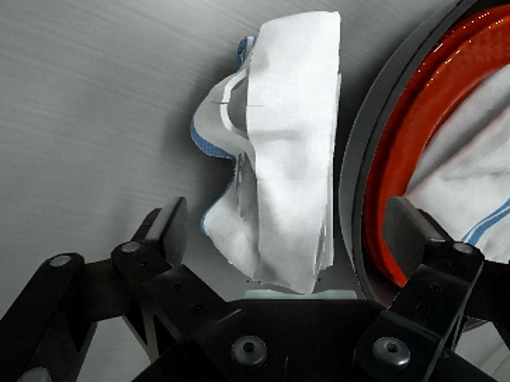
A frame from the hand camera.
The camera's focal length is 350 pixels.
### Is the white towel located at (294, 228)'s width under 30 mm? (yes/no)
no

### Range to the white towel located at (294, 228)?
182 mm

### I'm curious how long the white towel located at (294, 228) is.
137 mm

